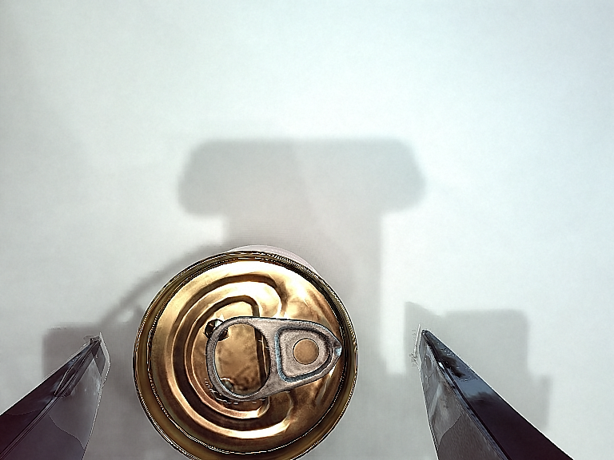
Question: What is the distance between the camera and the can located at column 245, row 386?
Answer: The can located at column 245, row 386 sits about 9.6cm away.

Question: Say the depth of the point at column 476, row 422.
Answer: It's about 7.7cm away.

Question: the point at column 296, row 337 further than 5.7cm from cam
Answer: Yes.

Question: Please tell me the depth of the point at column 336, row 354 as seen from the camera.
Answer: The depth is 9.5cm.

Question: How much is the distance from the point at column 238, row 324 to the can located at column 245, row 386?
Answer: Somewhere around 1.6cm.

Question: If I'm looking through this camera, how far away is the point at column 238, row 324?
Answer: It's 9.6cm away.

Question: distance from camera to the point at column 271, row 332?
Answer: Depth: 9.4cm.

